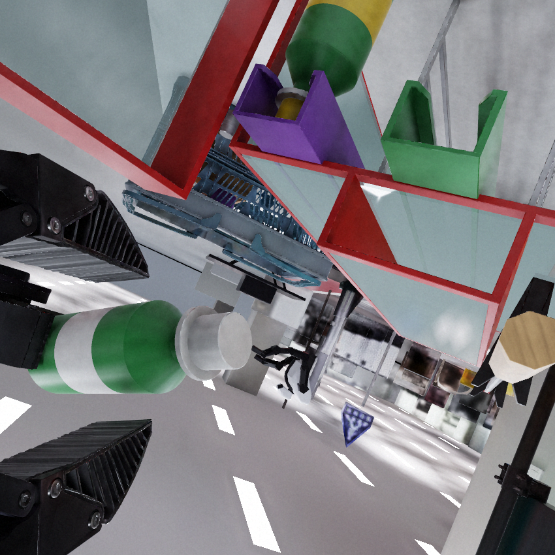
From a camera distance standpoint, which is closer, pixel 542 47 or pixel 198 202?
pixel 542 47

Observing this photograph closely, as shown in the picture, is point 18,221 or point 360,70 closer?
point 18,221

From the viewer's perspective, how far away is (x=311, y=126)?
7.96 inches

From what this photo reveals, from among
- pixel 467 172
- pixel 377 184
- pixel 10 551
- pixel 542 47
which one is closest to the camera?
pixel 10 551

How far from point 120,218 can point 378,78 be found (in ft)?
0.883

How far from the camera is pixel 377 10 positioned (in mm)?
219

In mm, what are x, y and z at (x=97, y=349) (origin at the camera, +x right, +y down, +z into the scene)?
(-74, 30, 176)

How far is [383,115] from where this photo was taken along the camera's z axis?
39.9 centimetres

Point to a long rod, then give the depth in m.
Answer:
[518, 362], 0.142 m

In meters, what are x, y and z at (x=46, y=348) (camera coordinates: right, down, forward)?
(-0.105, 0.033, 0.194)

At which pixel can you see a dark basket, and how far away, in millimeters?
(305, 262), 611 millimeters

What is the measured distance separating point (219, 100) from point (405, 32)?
0.461ft

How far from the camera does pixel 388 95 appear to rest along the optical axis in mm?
368

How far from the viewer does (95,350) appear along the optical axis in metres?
0.176

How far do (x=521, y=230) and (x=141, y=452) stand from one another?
17.7 cm

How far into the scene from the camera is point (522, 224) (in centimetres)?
17.8

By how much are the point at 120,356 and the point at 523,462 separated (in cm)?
164.8

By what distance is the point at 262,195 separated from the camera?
2.579 feet

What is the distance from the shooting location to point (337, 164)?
21.9 cm
